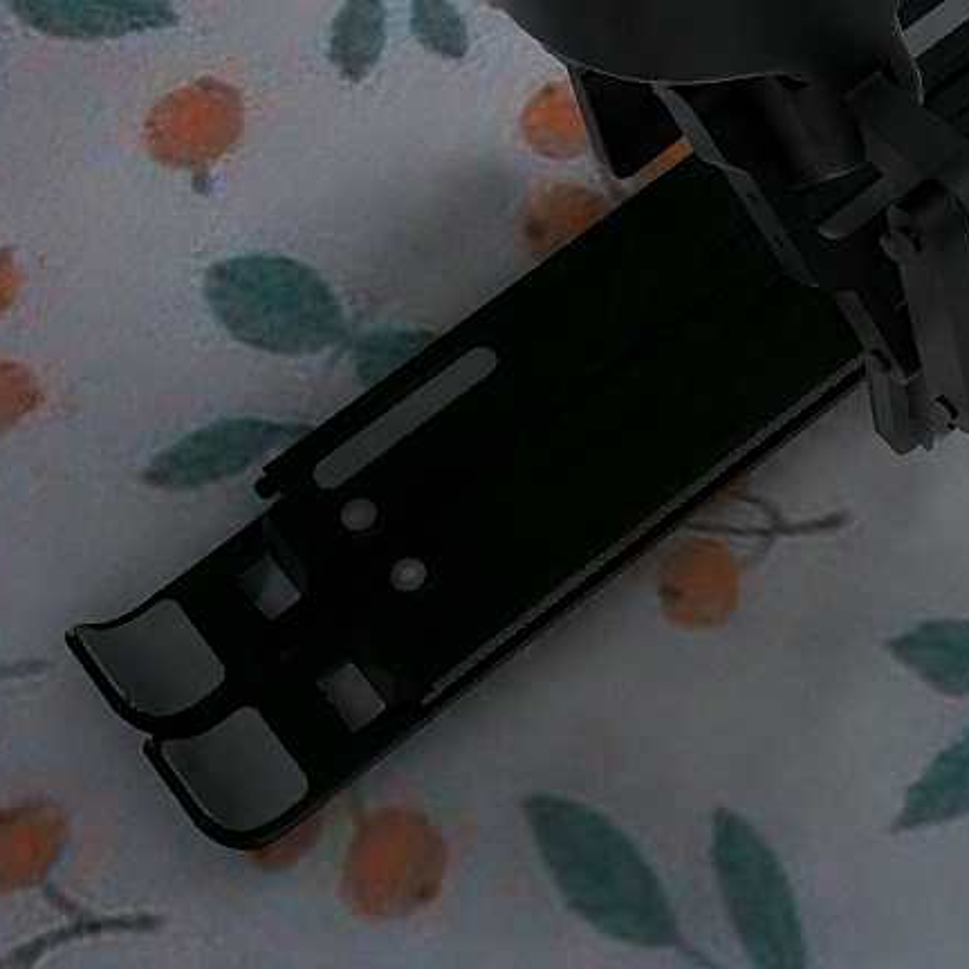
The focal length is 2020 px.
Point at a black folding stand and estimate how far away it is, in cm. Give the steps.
Location: (402, 541)
Edges: (375, 383), (560, 620)
Span in the image = sqrt((560 - 375)**2 + (620 - 383)**2) = 301 px
Real span ~ 6.6 cm
Distance from the camera = focal length * real span / span in the image = 2020 * 6.6 / 301 = 44.3 cm
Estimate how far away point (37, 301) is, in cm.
46.7
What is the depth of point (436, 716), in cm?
41.4
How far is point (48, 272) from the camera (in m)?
0.471
